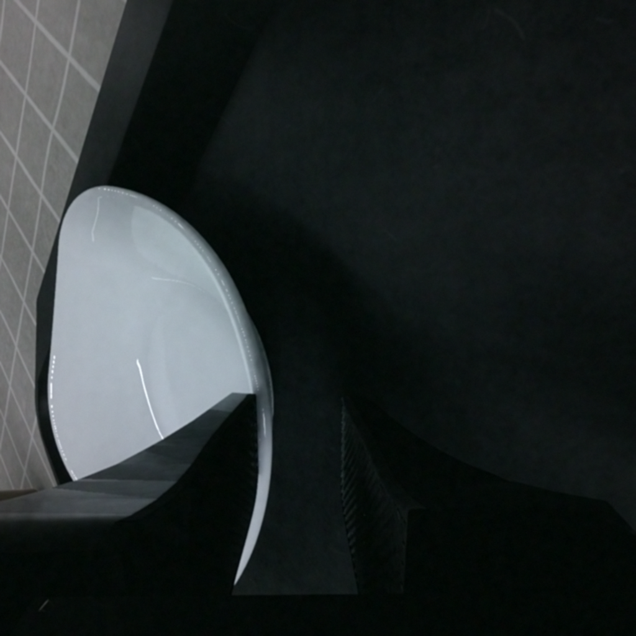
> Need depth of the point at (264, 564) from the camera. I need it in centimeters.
~17.1 cm
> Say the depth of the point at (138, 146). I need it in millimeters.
~168 mm
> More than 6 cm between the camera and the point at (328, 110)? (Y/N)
Y
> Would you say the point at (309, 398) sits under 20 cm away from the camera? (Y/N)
Y
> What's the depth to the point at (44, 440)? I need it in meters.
~0.253 m
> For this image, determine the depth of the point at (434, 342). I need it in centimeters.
~11.7 cm
